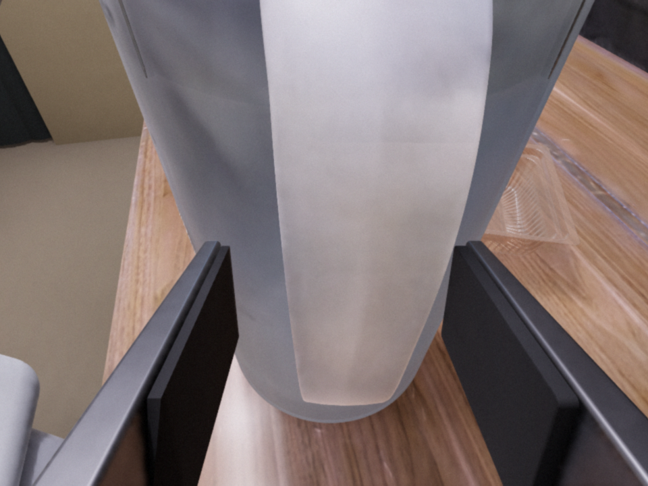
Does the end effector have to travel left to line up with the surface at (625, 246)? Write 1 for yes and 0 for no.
0
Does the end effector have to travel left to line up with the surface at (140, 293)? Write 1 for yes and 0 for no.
1
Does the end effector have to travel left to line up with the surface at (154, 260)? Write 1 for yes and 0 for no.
1
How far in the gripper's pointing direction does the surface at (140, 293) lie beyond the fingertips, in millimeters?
192 mm
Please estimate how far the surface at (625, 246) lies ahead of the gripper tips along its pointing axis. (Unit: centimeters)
24.4 cm
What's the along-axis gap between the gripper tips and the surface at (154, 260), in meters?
0.225 m
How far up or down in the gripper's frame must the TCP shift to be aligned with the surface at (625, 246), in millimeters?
down 104 mm
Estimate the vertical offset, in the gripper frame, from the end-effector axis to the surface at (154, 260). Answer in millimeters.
down 109 mm
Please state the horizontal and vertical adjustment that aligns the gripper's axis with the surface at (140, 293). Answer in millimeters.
left 150 mm, then down 121 mm
